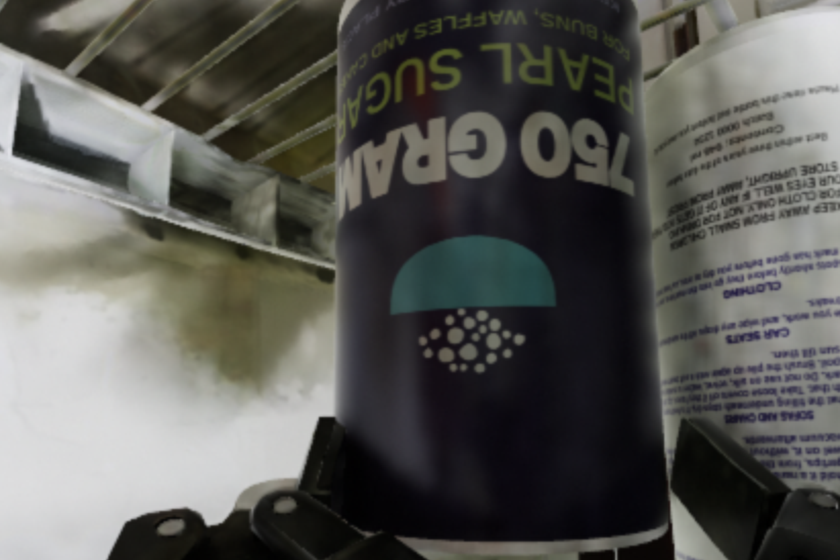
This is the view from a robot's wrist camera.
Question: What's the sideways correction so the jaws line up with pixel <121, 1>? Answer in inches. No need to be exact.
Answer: left: 7

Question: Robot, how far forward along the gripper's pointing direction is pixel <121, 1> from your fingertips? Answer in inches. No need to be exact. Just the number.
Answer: 9

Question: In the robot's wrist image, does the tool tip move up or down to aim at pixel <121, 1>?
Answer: up

